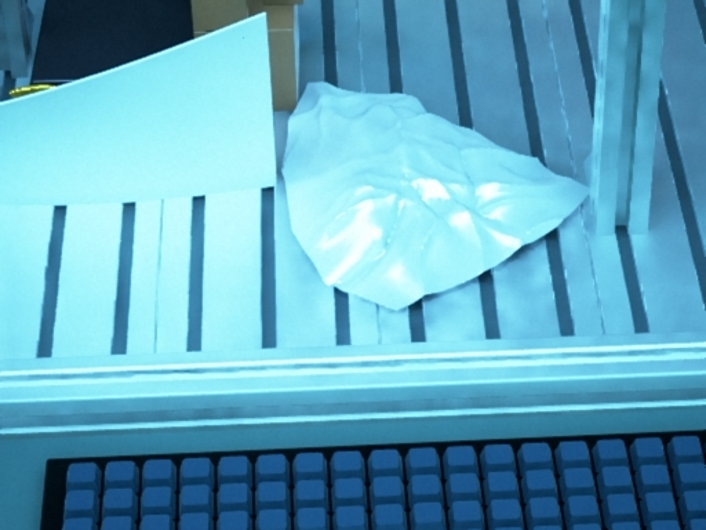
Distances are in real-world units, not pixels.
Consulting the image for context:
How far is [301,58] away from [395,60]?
59 mm

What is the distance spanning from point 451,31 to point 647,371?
34.5 centimetres

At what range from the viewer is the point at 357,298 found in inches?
47.41

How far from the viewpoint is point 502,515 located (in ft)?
3.512

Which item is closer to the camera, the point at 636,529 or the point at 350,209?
the point at 636,529

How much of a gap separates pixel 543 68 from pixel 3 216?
13.76 inches

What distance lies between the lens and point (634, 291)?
3.969ft

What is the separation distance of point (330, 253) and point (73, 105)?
16.3cm

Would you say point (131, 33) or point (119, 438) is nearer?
point (119, 438)

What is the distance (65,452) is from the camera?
3.740 feet

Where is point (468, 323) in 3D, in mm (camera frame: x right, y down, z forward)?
(62, 32, 1186)

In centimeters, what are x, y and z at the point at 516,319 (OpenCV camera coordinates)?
(8.8, 2.9, 118.8)

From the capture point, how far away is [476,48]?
1.386 metres

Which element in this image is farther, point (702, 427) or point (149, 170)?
point (149, 170)

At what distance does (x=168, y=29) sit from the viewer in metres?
1.385

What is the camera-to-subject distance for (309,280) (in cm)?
121.7

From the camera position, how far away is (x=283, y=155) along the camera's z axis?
130.6 cm
